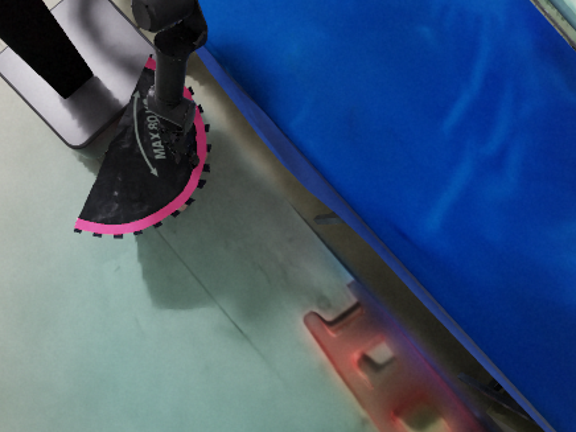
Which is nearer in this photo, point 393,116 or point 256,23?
point 256,23

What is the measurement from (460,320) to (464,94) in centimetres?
80.5

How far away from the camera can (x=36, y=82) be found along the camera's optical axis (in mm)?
1213

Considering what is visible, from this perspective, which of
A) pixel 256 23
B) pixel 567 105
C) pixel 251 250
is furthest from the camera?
pixel 251 250

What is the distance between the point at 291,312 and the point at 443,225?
0.930 m

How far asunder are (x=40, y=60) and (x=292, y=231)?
4.645 feet

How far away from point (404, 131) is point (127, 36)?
125.9 centimetres

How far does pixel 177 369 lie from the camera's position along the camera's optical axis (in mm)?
1638

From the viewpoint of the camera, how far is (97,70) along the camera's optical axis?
1.292 metres

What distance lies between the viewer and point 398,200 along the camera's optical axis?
122.1 cm

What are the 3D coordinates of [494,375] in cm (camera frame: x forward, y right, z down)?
(138.5, 73.5, 60.1)

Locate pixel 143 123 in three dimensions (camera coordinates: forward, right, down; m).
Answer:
(1.154, -0.581, -0.365)

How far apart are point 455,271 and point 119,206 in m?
1.258

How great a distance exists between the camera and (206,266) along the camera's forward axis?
5.599 feet

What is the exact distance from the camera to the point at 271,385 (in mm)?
1783

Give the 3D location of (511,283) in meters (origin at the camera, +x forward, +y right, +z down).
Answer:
(1.327, 0.755, 0.241)

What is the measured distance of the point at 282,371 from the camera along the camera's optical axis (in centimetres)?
180.3

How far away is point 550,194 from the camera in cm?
138.6

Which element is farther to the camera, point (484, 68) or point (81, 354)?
point (81, 354)

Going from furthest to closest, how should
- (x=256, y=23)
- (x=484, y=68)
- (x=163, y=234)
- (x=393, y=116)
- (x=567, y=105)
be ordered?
1. (x=163, y=234)
2. (x=567, y=105)
3. (x=484, y=68)
4. (x=393, y=116)
5. (x=256, y=23)

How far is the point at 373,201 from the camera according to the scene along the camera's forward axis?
47.05 inches

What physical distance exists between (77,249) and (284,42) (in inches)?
55.94
